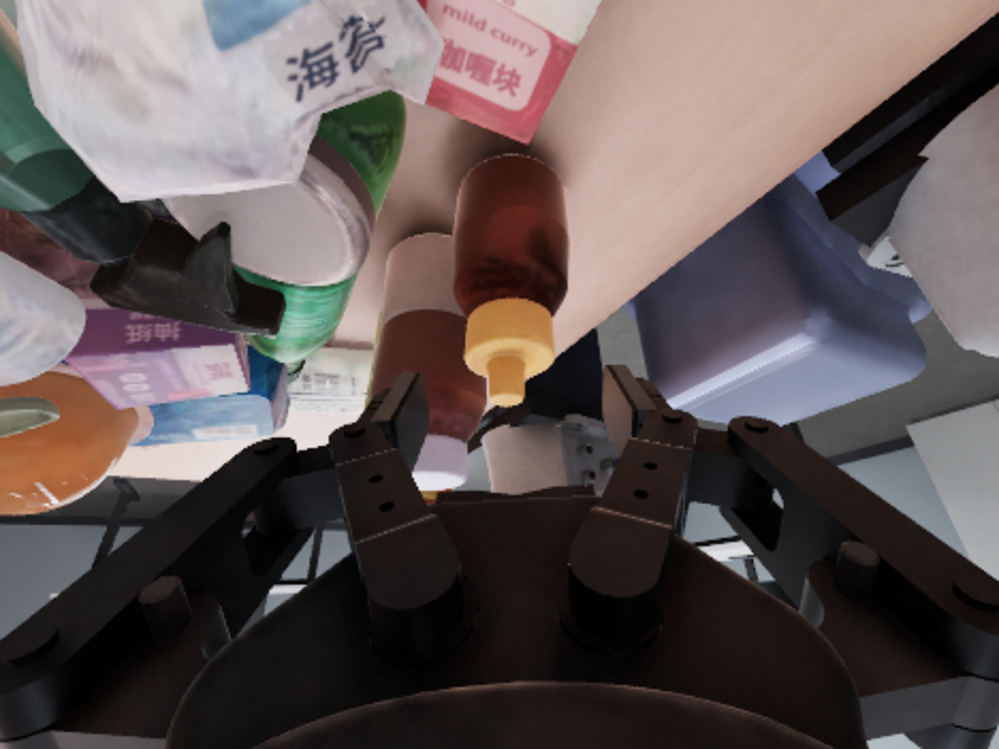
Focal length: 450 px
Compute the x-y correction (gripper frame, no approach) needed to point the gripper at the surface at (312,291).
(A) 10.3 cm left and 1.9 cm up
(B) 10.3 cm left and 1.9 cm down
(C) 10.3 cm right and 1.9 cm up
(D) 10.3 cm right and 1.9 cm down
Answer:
(A) 10.3 cm left and 1.9 cm up
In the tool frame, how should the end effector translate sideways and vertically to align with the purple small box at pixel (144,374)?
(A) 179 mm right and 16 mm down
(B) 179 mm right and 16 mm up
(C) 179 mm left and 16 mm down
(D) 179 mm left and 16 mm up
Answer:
(C) 179 mm left and 16 mm down
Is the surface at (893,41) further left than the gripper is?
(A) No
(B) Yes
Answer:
(A) No
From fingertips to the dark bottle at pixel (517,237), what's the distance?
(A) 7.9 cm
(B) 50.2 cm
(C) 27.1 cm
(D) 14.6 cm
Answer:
(A) 7.9 cm
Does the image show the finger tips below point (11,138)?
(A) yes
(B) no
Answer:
(A) yes
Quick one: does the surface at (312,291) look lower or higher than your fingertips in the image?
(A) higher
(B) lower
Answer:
(A) higher
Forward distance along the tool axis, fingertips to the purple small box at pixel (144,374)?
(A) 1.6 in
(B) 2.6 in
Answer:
(B) 2.6 in
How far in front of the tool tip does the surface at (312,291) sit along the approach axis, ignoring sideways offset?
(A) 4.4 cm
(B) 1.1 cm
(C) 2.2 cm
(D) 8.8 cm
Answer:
(D) 8.8 cm
